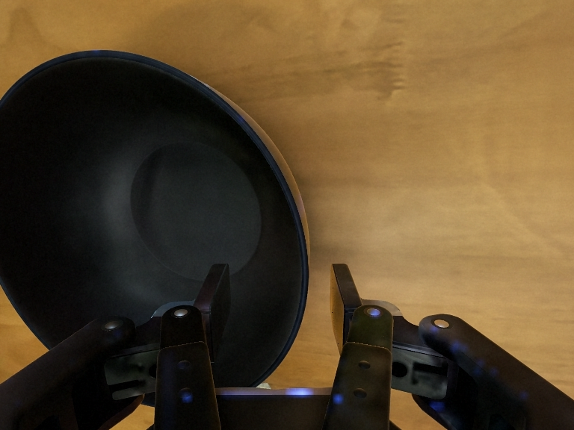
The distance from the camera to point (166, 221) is 231 mm.
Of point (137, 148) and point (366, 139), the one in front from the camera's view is point (366, 139).
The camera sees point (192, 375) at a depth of 81 mm.
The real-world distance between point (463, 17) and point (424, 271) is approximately 122 mm.
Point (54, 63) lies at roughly 149 mm from the camera.
